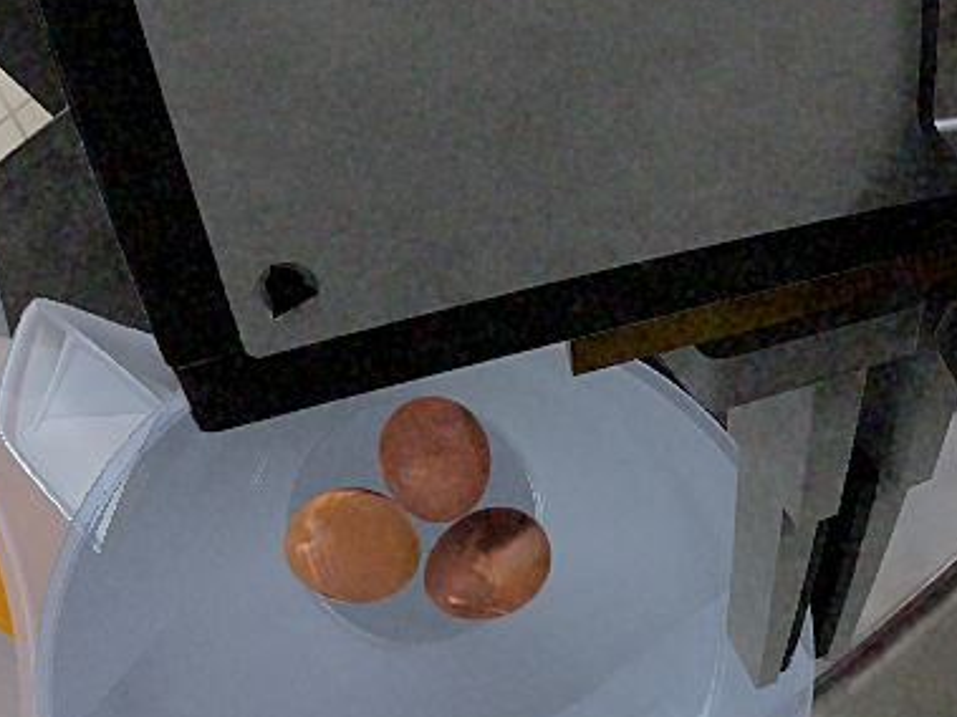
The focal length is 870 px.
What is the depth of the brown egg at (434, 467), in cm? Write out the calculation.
Real size ≈ 4.5 cm
Opposite edges: (434, 396), (434, 521)
Size in pixels = 521 − 396 = 125 px
Distance = focal length × real size / size in pixels = 870 × 4.5 / 125 = 31.3 cm
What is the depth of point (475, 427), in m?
0.307
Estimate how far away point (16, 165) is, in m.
0.348
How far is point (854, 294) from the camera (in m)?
0.073
